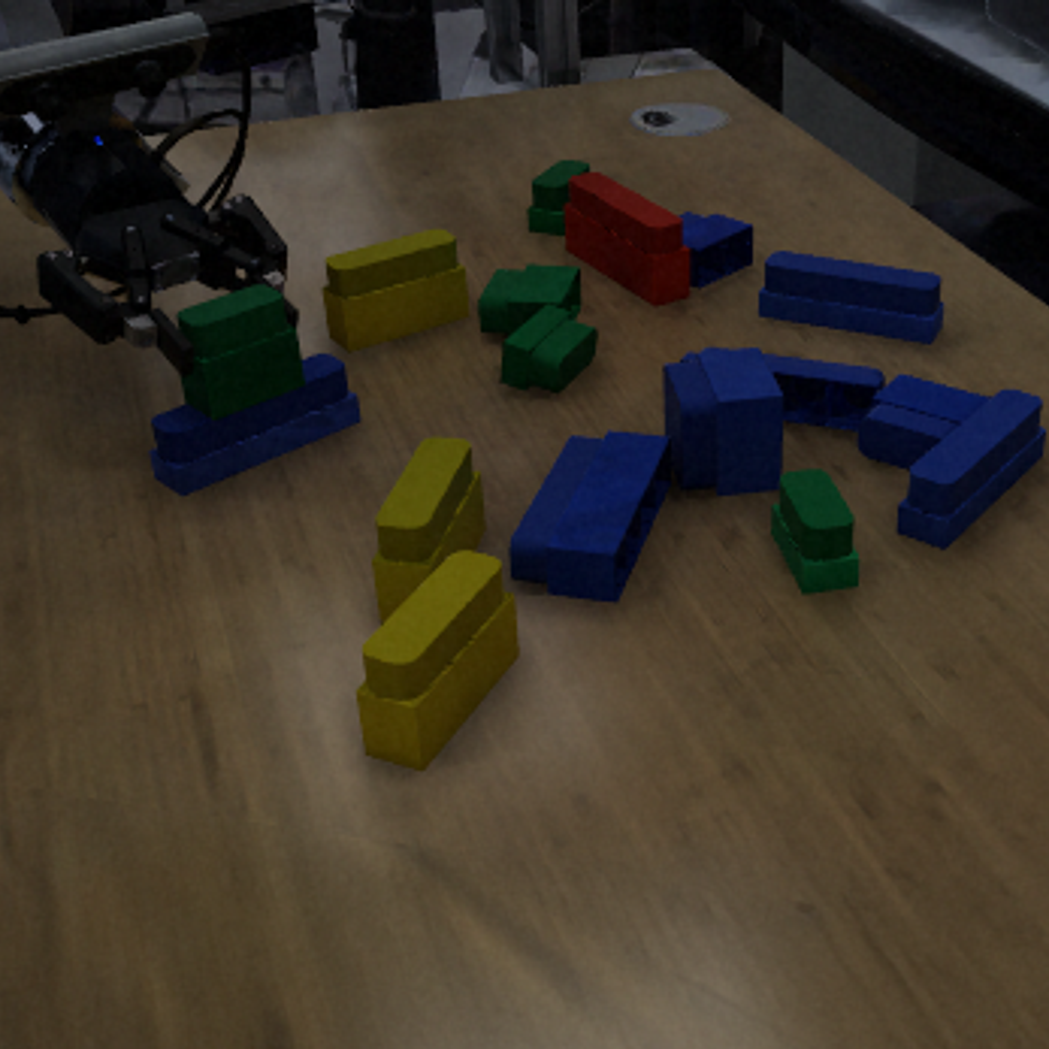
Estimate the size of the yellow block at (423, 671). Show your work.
Real span ≈ 10.1 cm
Edge pixels: (362, 745), (501, 579)
Apparent span = √((501 - 362)² + (745 - 579)²) = 217 px
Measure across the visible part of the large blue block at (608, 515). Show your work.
Real span ≈ 6.7 cm
Edge pixels: (541, 485), (649, 534)
Apparent span = √((649 - 541)² + (534 - 485)²) = 119 px
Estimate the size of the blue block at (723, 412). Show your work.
Real span ≈ 8.6 cm
Edge pixels: (719, 351), (729, 495)
Apparent span = √((729 - 719)² + (495 - 351)²) = 144 px
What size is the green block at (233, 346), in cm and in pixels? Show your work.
Real span ≈ 6.4 cm
Edge pixels: (217, 298), (253, 405)
Apparent span = √((253 - 217)² + (405 - 298)²) = 113 px
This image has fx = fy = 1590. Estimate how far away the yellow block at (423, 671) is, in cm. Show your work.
Depth = focal length · real span / apparent span = 1590 · 10.1 / 217 = 74.0 cm
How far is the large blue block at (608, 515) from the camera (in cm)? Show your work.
Depth = focal length · real span / apparent span = 1590 · 6.7 / 119 = 89.5 cm
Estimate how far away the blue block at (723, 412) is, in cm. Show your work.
Depth = focal length · real span / apparent span = 1590 · 8.6 / 144 = 95.0 cm
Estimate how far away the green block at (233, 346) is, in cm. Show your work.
Depth = focal length · real span / apparent span = 1590 · 6.4 / 113 = 90.1 cm
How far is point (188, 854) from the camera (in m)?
0.680
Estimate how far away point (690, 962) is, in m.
0.629
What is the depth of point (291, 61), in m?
1.559
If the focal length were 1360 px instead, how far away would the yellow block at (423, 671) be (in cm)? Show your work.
Depth = focal length · real span / apparent span = 1360 · 10.1 / 217 = 63.3 cm
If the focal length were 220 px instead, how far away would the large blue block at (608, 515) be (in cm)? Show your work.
Depth = focal length · real span / apparent span = 220 · 6.7 / 119 = 12.4 cm
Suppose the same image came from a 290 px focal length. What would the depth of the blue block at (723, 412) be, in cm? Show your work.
Depth = focal length · real span / apparent span = 290 · 8.6 / 144 = 17.3 cm
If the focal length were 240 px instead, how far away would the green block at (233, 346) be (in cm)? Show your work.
Depth = focal length · real span / apparent span = 240 · 6.4 / 113 = 13.6 cm
